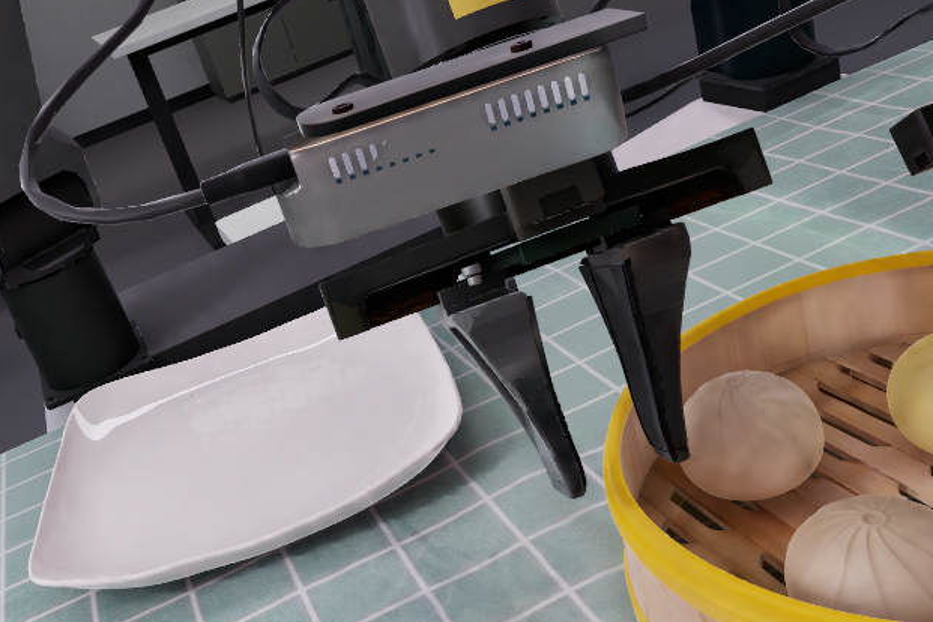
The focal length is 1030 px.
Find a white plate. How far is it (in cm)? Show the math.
Location: (147, 458)
Endpoints: (39, 519), (452, 374)
Apparent size = √((452 - 39)² + (519 - 374)²) = 438 px
Actual size ≈ 24.0 cm
Depth = focal length · actual size / apparent size = 1030 · 24.0 / 438 = 56.4 cm
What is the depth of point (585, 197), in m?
0.291
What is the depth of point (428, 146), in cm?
24.2
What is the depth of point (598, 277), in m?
0.337
